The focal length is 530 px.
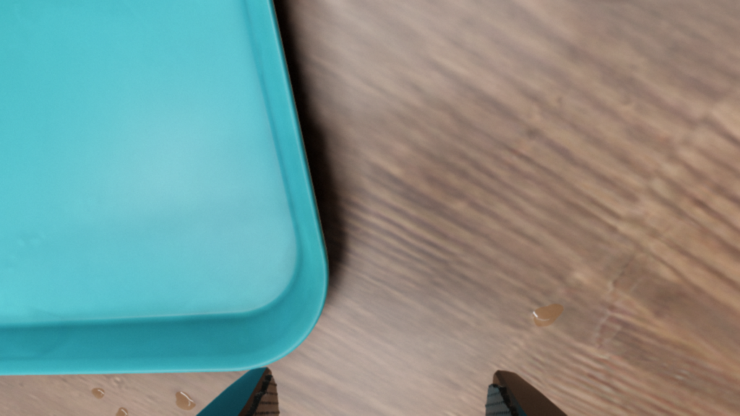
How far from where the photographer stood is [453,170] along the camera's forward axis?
0.179 metres

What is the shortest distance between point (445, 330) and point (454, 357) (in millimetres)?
13

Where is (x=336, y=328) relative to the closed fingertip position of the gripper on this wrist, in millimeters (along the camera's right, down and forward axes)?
(-16, 14, 119)

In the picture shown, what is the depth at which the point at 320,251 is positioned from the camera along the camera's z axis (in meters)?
0.178

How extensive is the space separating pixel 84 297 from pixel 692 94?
0.242m

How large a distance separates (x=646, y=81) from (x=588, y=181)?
0.034 m

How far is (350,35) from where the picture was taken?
16.7 centimetres

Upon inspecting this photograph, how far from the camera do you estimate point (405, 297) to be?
7.98 inches

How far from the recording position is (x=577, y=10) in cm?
15.2

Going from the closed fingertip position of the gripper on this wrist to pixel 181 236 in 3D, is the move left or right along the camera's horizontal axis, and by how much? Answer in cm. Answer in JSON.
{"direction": "left", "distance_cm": 7.6}

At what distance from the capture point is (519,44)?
159 millimetres

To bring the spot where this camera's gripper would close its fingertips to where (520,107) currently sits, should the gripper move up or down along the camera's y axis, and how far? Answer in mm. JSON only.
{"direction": "up", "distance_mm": 67}

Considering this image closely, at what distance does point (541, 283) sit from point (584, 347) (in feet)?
0.103

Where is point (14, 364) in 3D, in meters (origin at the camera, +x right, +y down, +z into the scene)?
(-0.156, 0.069, 0.232)

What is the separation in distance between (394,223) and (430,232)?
13mm

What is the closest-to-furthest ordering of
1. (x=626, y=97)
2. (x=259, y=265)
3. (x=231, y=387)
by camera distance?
(x=231, y=387)
(x=626, y=97)
(x=259, y=265)

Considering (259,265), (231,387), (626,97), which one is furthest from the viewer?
(259,265)

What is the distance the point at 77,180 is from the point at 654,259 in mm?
213

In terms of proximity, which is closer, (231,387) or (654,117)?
(231,387)

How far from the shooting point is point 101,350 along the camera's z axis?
0.737 ft

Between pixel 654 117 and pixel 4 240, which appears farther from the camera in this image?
pixel 4 240

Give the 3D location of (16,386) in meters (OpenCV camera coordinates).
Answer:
(-0.178, 0.090, 0.267)

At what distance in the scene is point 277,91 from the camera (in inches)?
6.32

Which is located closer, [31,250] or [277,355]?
[277,355]

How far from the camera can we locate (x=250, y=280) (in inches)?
8.24

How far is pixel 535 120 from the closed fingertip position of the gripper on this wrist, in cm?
10.7

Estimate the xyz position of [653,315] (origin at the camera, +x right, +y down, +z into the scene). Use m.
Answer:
(0.100, 0.038, 0.187)
